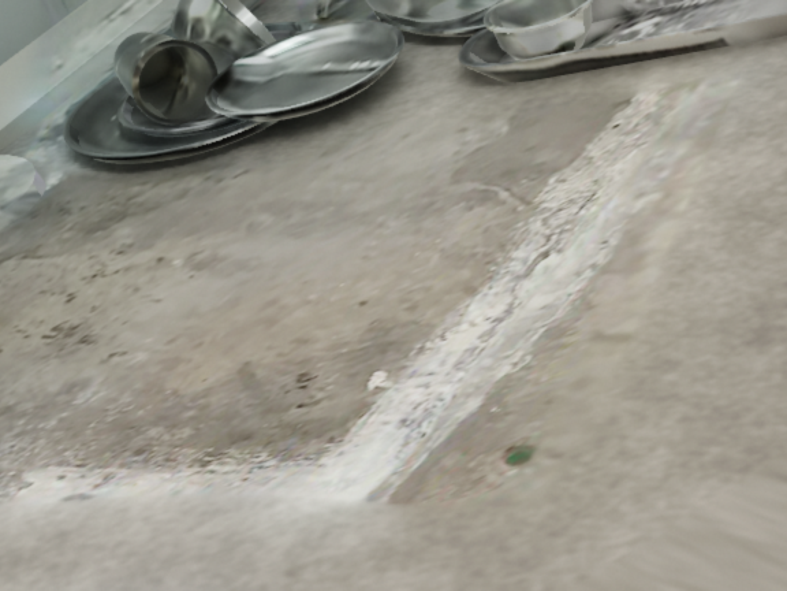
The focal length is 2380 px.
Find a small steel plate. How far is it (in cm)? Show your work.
Pixel: (267, 70)
Edge pixels: (207, 105), (404, 40)
Size in the image = sqrt((404 - 207)^2 + (105 - 40)^2) = 207 px
Real size ≈ 16.3 cm
Distance from the camera = focal length * real size / size in the image = 2380 * 16.3 / 207 = 187.4 cm
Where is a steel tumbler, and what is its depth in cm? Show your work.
Pixel: (172, 63)
Edge pixels: (152, 120), (172, 38)
Size in the image = sqrt((172 - 152)^2 + (120 - 38)^2) = 84 px
Real size ≈ 6.8 cm
Distance from the camera = focal length * real size / size in the image = 2380 * 6.8 / 84 = 192.7 cm
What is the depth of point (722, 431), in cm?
130.2
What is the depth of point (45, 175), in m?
1.92
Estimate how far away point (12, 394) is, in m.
1.56
